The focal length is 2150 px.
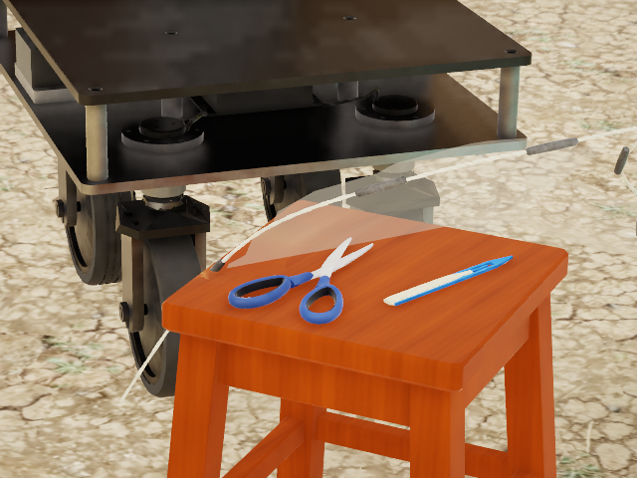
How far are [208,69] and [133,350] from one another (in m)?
0.36

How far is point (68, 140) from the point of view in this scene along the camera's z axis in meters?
2.17

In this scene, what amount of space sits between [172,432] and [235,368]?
8.3 centimetres

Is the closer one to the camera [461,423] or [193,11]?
[461,423]

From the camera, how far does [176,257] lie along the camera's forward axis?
2180mm

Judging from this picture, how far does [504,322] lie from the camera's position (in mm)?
1700

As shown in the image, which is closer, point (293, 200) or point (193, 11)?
point (193, 11)

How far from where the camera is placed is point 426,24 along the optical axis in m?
2.26

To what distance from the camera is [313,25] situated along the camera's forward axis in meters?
2.25

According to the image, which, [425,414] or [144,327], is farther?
[144,327]

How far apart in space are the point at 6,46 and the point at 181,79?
0.45 m

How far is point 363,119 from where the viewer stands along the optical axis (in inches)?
88.09

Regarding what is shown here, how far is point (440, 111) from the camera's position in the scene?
7.480 ft

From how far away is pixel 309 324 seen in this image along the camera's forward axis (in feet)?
5.53

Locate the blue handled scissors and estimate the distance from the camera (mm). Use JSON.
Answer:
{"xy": [267, 298], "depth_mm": 1711}

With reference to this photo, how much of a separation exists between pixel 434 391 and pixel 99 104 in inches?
21.31

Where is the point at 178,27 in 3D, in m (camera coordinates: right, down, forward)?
(-0.145, -0.220, 2.235)

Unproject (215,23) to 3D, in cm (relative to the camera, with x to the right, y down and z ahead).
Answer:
(-10.8, -22.5, 225.0)
